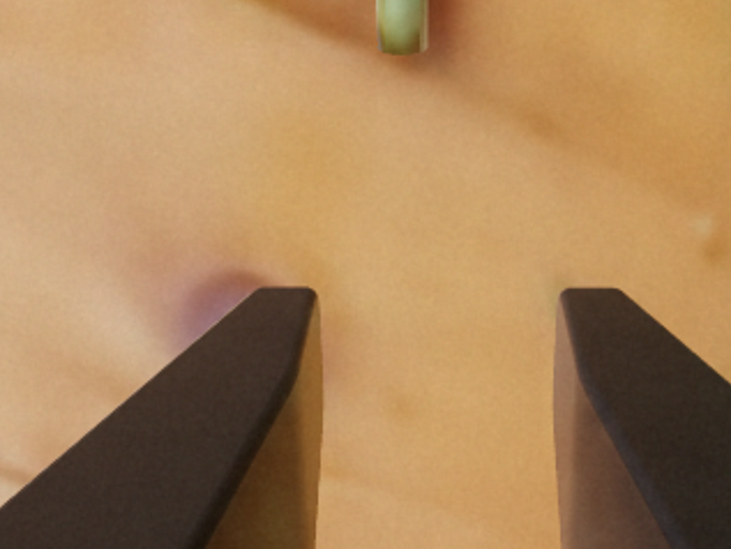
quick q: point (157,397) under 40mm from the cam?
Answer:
nope
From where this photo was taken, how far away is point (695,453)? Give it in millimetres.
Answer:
71
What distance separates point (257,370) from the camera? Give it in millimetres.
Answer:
81
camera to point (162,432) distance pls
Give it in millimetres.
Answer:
74
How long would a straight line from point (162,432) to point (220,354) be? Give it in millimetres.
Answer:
10
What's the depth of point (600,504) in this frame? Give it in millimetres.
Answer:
77
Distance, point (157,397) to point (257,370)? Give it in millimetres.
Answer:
6
